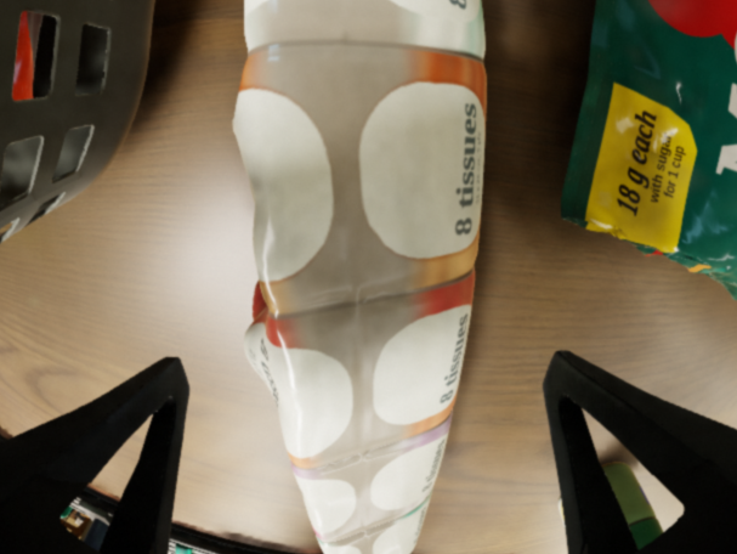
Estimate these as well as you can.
Input: distance from camera to the long multicoloured pack at <391, 248>? No need to be exact. Spell it out.
Output: eight centimetres
Input: What's the straight distance from the spot at <679, 147> over to the long multicoloured pack at <391, 248>? No need to be exact. Spell it out.
Output: ten centimetres
Input: Check if the spot at <539, 360> is closer to camera than the spot at <148, 369>. (Y/N)
Output: N
Input: Give me the range from the camera to the spot at <679, 147>. No need to be exact. Spell it out.
Output: eight centimetres
